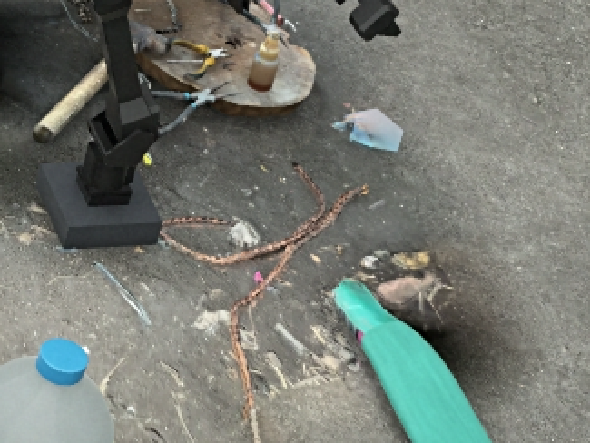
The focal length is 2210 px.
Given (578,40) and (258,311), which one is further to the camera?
(578,40)

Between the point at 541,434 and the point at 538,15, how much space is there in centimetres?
112.8

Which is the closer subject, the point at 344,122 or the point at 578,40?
the point at 344,122

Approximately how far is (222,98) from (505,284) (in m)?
0.514

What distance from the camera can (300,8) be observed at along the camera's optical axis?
3738mm

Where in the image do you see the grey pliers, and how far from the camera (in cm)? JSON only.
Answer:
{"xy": [186, 113], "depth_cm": 334.4}

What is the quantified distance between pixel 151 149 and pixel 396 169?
0.401 m

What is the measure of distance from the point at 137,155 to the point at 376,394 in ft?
1.531

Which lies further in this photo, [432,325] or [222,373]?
[432,325]

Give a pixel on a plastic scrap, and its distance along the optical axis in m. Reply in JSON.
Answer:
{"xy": [369, 129], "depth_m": 3.494}

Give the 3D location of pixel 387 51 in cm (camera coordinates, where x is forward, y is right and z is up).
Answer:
(369.8, 15.5, 28.4)

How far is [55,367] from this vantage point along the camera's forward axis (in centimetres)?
233.0

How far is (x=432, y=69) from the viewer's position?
3.712m

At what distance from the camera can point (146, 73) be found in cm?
346.1

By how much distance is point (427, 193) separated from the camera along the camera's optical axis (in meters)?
3.434

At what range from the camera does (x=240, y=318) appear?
121.03 inches

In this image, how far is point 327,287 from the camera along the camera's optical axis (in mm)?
3203

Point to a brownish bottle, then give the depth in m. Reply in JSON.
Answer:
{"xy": [267, 53], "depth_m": 3.374}

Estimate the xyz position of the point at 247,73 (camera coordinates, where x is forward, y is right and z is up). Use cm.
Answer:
(344.7, -7.4, 23.1)

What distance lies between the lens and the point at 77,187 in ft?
10.223
